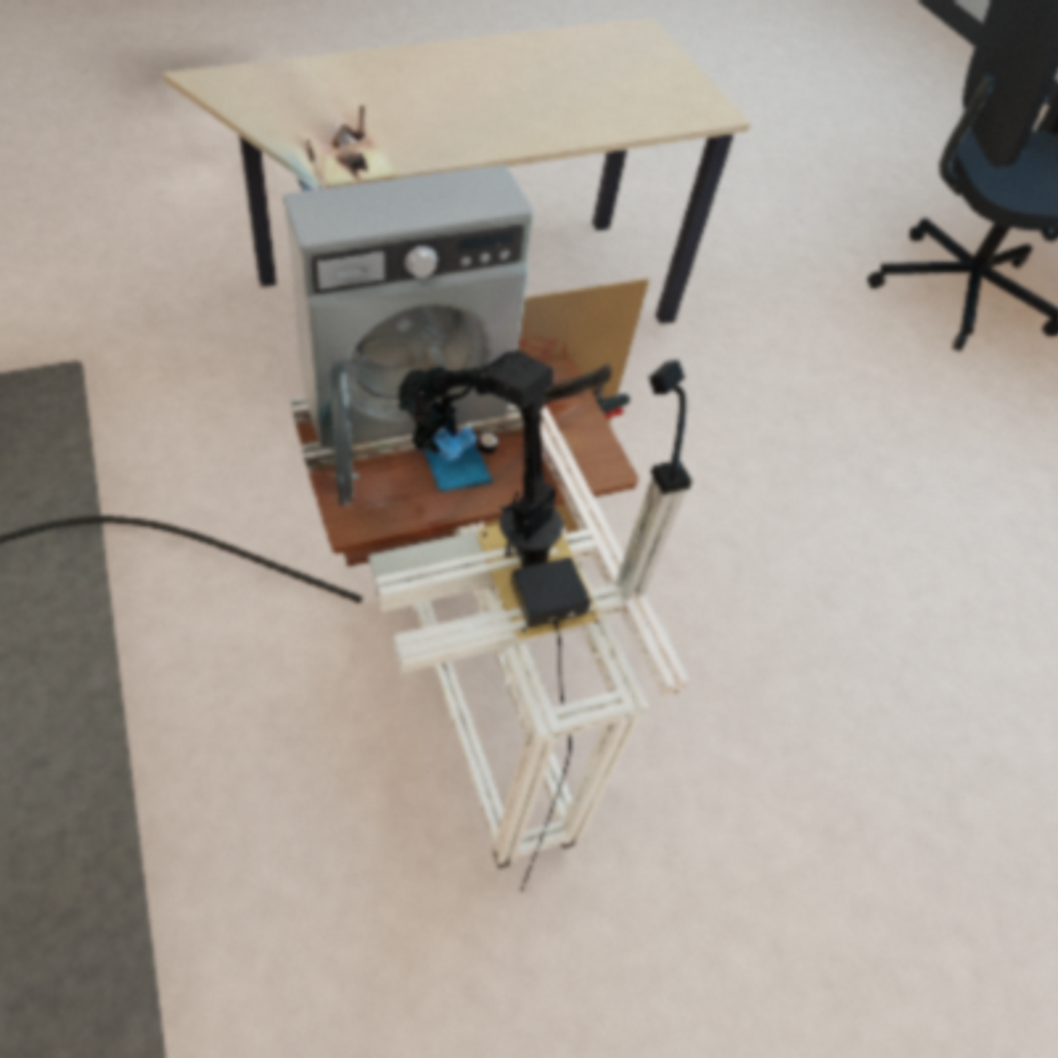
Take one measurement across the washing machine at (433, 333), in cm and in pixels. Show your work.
Real size ≈ 38.0 cm
Edges: (298, 351), (520, 323)
Apparent size = √((520 - 298)² + (351 - 323)²) = 224 px
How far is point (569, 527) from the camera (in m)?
2.494
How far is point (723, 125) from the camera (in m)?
2.546
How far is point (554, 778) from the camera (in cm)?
205.1
